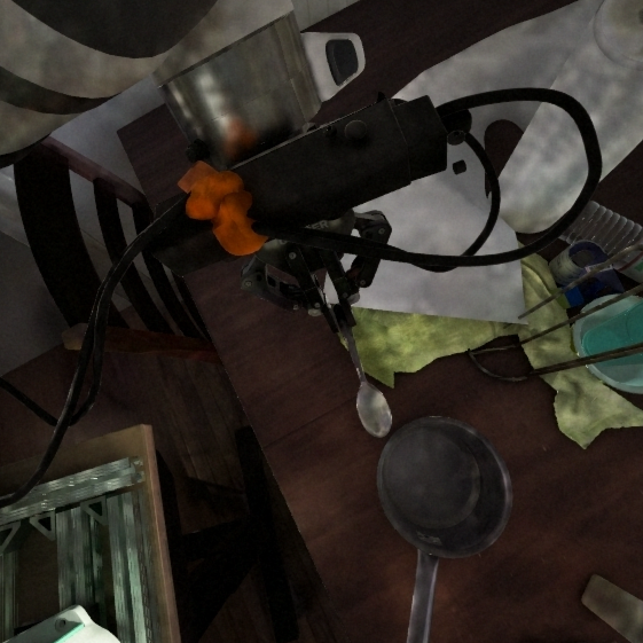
### Distance from camera to the silver spoon at (375,418): does it exceed 20 cm?
yes

### How much distance lies between the metal pot at (430,500) and the silver spoon at (375,418), point to point? I need it in centimetres. Just the number.
22.4

### I want to know how far the surface at (481,604) is from the camera. I need it in centimetres. Just the number.
44.7

### From this vantage point, how far off is the metal pot at (430,500)? I need it in centimetres. Just the number.
47.7

